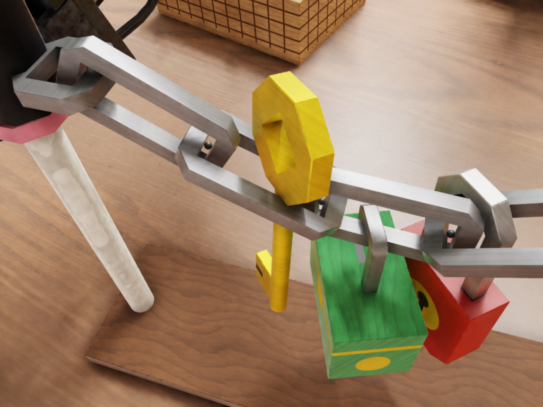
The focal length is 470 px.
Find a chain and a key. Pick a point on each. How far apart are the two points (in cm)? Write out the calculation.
Chain: pixel (61, 88), depth: about 13.2 cm
Key: pixel (291, 165), depth: about 14.4 cm
Offset across the image: about 6.8 cm
Depth offset = 14.4 - 13.2 = 1.2 cm
Total distance = sqrt(offset across the image^2 + depth offset^2) = sqrt(6.8^2 + 1.2^2) = 6.9 cm
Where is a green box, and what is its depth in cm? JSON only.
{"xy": [390, 336], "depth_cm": 15.6}
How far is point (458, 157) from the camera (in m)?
0.346
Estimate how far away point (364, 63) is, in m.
0.421
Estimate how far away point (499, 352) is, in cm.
24.6
